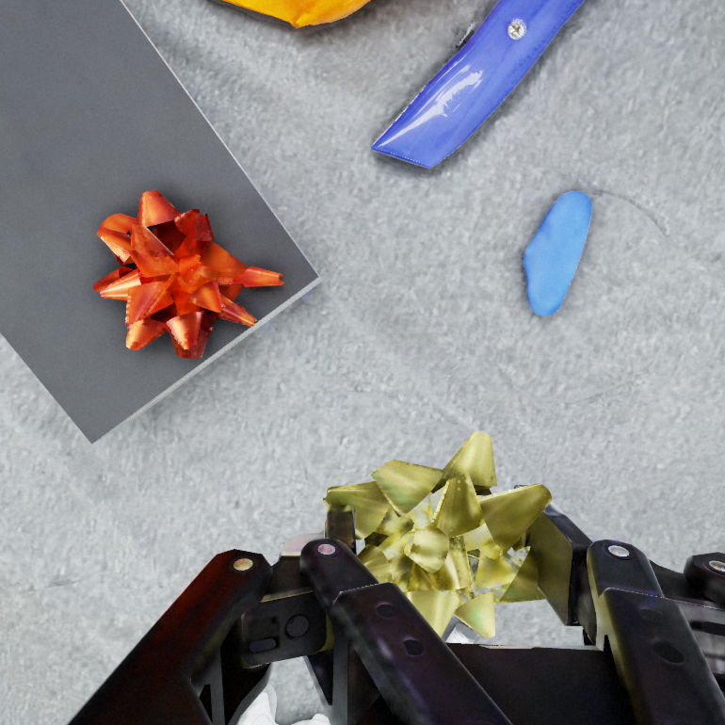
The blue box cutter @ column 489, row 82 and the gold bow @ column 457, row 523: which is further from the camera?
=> the blue box cutter
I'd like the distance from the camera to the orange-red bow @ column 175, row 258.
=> 200 millimetres
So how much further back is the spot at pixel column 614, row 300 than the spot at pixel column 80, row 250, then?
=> 75 millimetres
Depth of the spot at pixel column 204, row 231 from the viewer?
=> 188 millimetres
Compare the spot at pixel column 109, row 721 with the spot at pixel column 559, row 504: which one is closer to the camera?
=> the spot at pixel column 109, row 721
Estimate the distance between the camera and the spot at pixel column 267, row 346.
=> 278 millimetres
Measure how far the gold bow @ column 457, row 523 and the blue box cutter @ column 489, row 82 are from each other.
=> 215 millimetres
